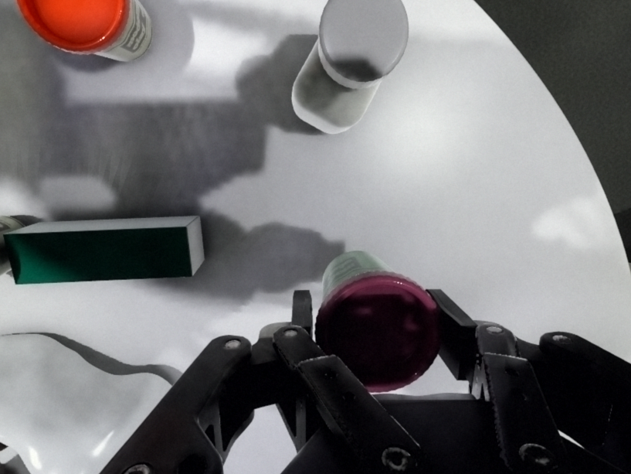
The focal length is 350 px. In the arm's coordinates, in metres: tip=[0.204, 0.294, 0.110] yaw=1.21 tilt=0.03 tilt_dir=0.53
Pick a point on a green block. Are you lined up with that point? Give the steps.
Green block: at (80, 243)
Going straight down, the gripper lands at: (355, 283)
Offset right in the image ≈ -0.165 m
Offset up in the image ≈ 0.015 m
Image right, in the arm's axes = (cos(yaw), sin(yaw)) = (cos(1.21), sin(1.21)) = (0.353, 0.936)
Image up, in the arm's axes = (-sin(yaw), cos(yaw)) = (-0.936, 0.353)
Move = offset right × image right + offset up × image up = -0.165 × (0.353, 0.936) + 0.015 × (-0.936, 0.353) = (-0.072, -0.149) m
New position = tip + move = (0.204, 0.294) + (-0.072, -0.149) = (0.132, 0.145) m
Length of the move = √((-0.072)² + (-0.149)²) = 0.165 m
Lined up (within 0.02 m)? 0.165 ≥ 0.02, so no
